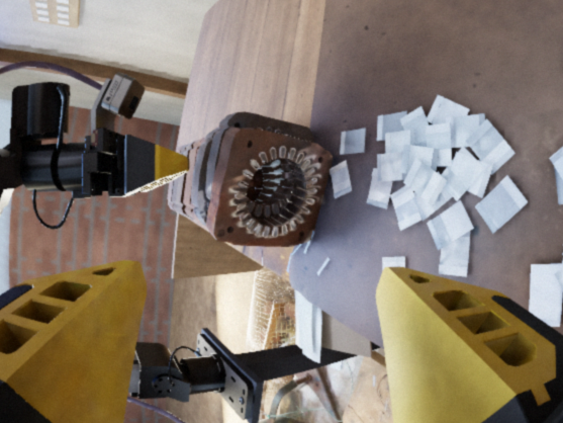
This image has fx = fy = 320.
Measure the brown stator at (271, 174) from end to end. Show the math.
True span ≈ 11.6 cm
Opposite edges: (254, 245), (281, 134)
Span in the image = sqrt((281 - 254)^2 + (245 - 134)^2) = 114 px
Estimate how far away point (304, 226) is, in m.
0.357
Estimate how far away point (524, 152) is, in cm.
17.8
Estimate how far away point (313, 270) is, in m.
0.357
